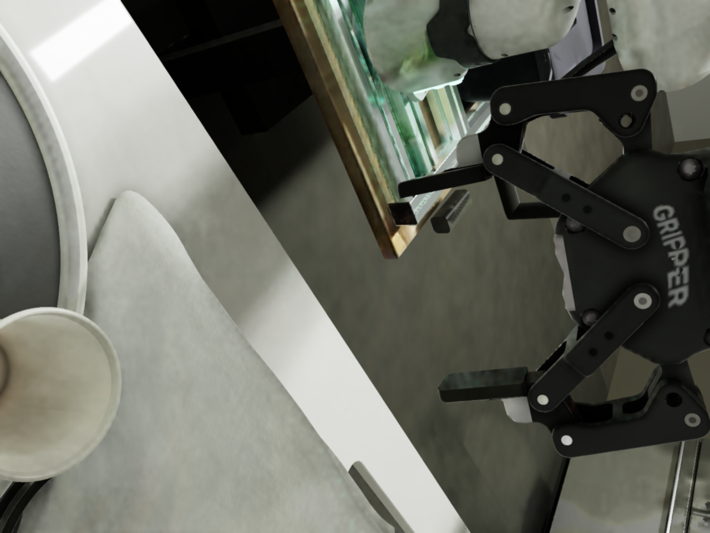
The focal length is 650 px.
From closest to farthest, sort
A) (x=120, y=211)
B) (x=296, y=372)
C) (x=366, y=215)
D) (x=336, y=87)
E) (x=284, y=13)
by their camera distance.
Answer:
(x=120, y=211) < (x=296, y=372) < (x=284, y=13) < (x=336, y=87) < (x=366, y=215)

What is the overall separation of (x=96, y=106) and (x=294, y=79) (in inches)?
46.08

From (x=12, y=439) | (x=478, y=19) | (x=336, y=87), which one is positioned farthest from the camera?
(x=336, y=87)

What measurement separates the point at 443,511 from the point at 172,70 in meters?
0.933

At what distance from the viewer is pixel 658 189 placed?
238 millimetres

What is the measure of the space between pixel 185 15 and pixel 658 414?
144.3cm

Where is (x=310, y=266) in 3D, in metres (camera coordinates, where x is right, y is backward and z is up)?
(-0.139, -2.014, 0.001)

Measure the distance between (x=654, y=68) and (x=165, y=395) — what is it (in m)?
0.583

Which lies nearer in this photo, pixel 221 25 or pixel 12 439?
pixel 12 439

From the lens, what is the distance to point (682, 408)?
0.247m

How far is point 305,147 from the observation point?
199.5cm

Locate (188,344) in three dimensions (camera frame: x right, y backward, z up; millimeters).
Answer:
(-112, -435, -53)

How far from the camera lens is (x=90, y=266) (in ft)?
1.632

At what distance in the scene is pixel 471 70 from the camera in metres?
1.071

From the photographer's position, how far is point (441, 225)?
101.2 centimetres

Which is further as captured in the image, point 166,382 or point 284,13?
point 284,13

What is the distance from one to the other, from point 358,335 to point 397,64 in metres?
1.474

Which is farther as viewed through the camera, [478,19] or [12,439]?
[478,19]

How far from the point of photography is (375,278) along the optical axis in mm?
2293

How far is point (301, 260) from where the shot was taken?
6.500 feet

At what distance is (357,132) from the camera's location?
2.949 ft

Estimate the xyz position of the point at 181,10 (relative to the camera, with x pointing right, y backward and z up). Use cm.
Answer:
(-38.9, -145.0, 57.5)

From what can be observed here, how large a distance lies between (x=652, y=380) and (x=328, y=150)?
1875mm
